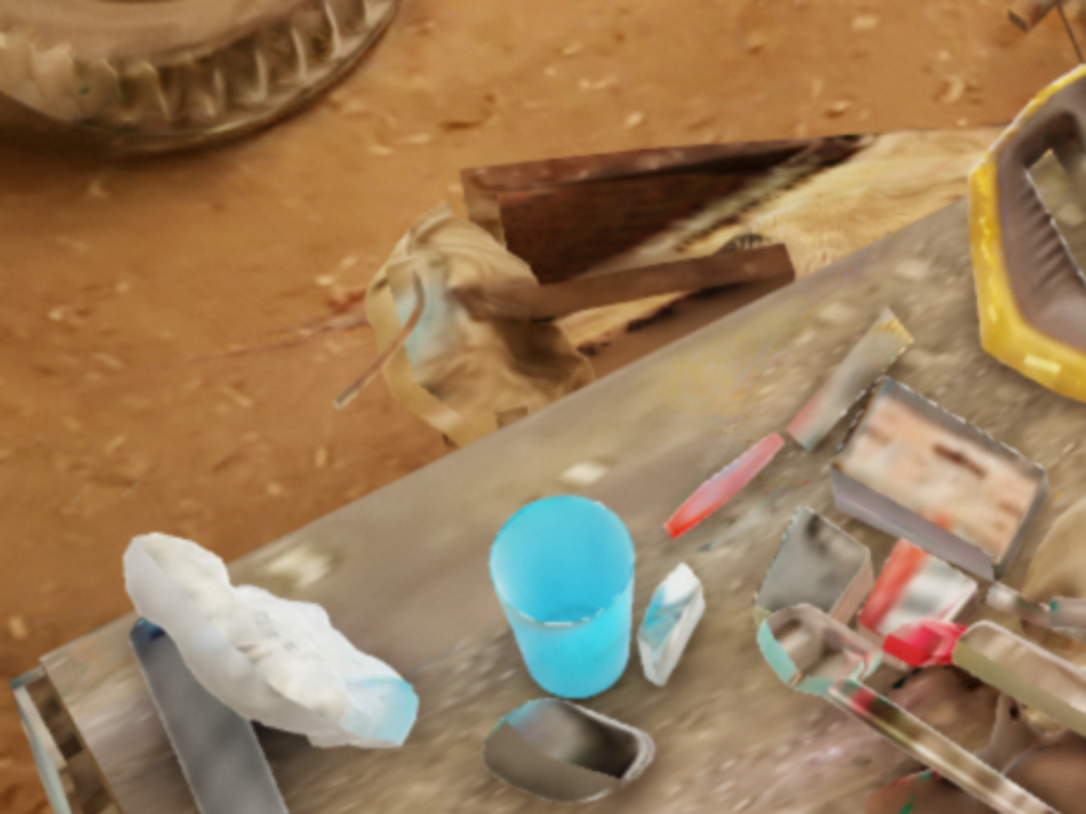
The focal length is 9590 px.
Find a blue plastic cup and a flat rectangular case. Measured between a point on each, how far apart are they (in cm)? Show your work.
Blue plastic cup: pixel (557, 588), depth: about 456.9 cm
Flat rectangular case: pixel (964, 481), depth: about 457.7 cm
Difference across the image: about 20.0 cm
Depth difference = 457.7 - 456.9 = 0.8 cm
Distance = sqrt(difference across the image^2 + depth difference^2) = sqrt(20.0^2 + 0.8^2) = 20.0 cm
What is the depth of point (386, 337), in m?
5.196
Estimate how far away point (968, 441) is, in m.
4.586
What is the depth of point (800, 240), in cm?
529.0
